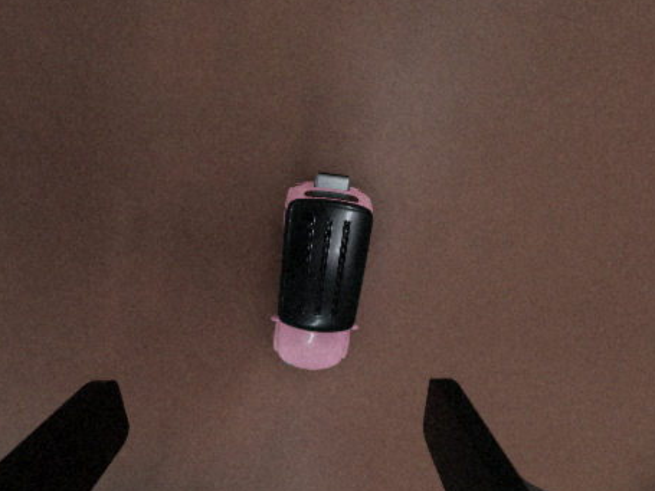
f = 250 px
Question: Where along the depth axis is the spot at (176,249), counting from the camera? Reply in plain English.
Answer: 0.172 m from the camera.

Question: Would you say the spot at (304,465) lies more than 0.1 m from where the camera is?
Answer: Yes

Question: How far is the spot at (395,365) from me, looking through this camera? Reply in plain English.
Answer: It's about 0.201 m away.

